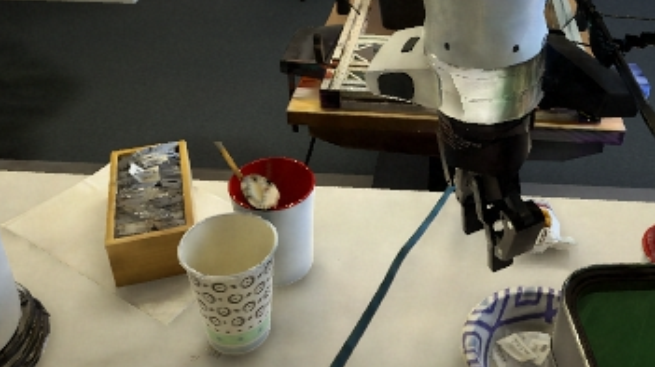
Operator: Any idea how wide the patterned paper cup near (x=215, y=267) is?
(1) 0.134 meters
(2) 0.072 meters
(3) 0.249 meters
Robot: (2)
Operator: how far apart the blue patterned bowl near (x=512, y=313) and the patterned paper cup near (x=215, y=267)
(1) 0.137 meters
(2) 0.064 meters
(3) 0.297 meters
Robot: (3)
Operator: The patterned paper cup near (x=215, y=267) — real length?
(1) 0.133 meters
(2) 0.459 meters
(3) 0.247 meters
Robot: (1)
